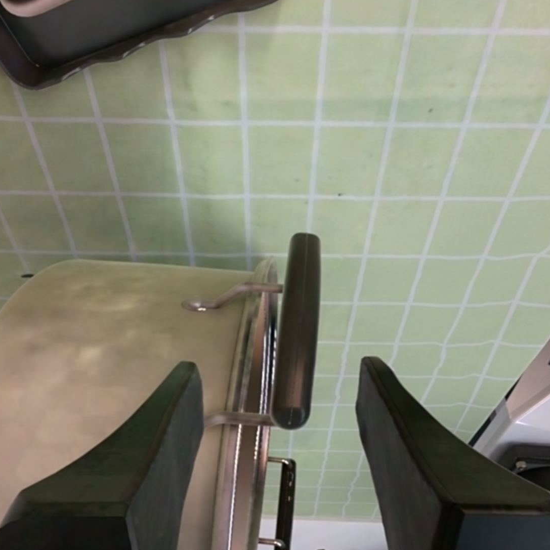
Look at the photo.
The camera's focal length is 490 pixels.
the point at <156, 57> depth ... 24cm
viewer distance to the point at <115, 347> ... 21cm
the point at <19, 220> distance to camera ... 31cm
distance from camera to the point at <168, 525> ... 11cm
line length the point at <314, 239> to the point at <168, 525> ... 12cm
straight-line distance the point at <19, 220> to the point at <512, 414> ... 45cm
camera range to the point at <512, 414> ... 47cm
